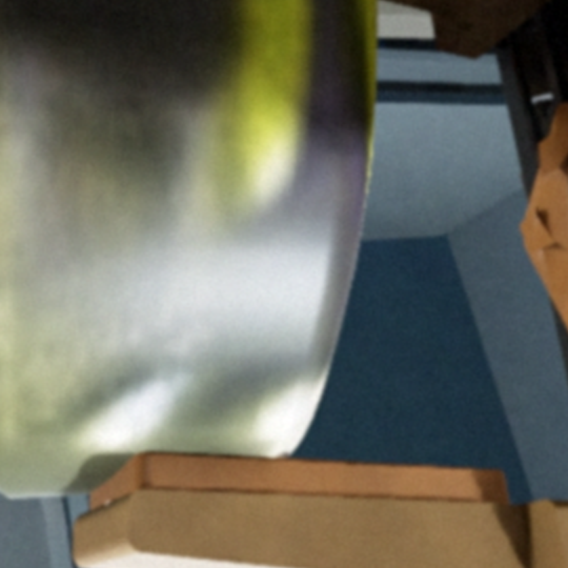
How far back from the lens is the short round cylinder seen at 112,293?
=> About 0.060 m
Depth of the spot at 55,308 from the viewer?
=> About 0.060 m
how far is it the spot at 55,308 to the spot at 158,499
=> About 0.019 m
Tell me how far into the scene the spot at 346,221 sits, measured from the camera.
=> About 0.064 m
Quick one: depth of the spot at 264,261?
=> About 0.063 m
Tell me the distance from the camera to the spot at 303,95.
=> About 0.061 m
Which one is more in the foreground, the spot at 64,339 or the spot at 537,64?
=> The spot at 64,339
